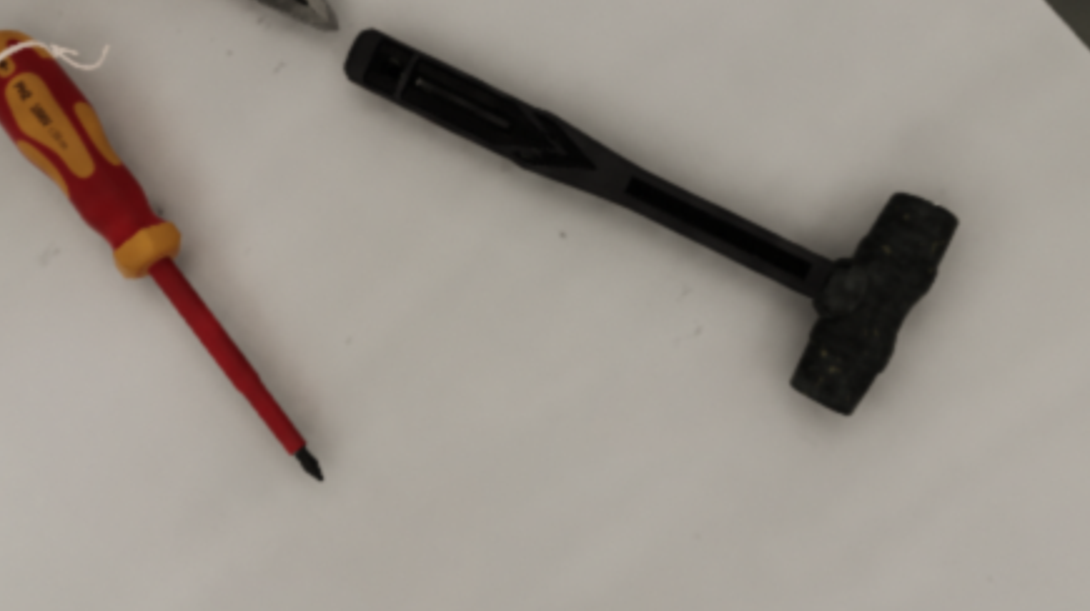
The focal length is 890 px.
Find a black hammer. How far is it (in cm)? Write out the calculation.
Location: (863, 306)
Edges: (353, 42), (905, 317)
Span in the image = sqrt((905 - 353)^2 + (317 - 42)^2) = 617 px
Actual span: about 20.4 cm
Depth = focal length * actual span / span in the image = 890 * 20.4 / 617 = 29.4 cm
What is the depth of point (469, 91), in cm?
30.9
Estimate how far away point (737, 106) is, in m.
0.307
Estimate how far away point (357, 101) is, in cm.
33.0
